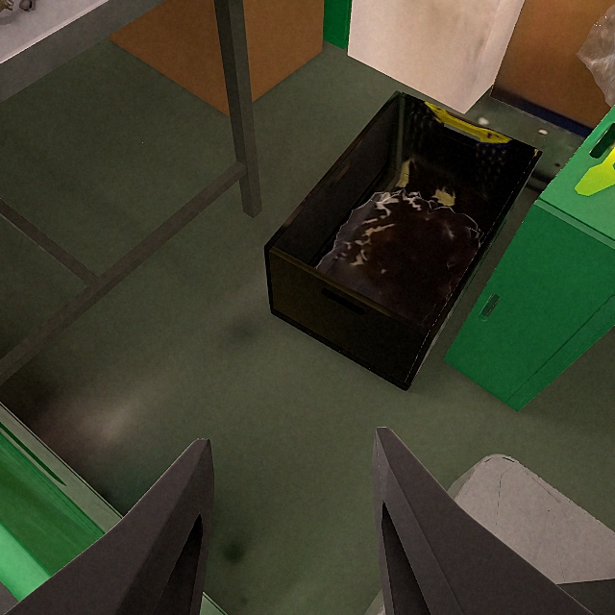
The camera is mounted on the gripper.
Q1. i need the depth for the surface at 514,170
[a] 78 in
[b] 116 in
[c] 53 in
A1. c

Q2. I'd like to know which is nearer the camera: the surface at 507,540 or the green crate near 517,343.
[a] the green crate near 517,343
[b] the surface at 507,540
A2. b

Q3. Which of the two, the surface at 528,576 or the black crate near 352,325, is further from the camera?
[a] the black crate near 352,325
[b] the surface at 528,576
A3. a

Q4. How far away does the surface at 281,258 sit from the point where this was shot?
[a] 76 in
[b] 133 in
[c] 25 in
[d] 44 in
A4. d

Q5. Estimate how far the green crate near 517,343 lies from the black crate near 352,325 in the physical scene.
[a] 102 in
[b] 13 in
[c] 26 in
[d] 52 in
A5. b

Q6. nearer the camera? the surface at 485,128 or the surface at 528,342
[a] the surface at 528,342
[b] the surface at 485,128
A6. a

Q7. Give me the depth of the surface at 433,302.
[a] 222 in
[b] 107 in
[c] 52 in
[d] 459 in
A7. c

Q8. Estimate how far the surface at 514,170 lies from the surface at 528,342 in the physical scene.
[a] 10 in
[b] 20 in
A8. b

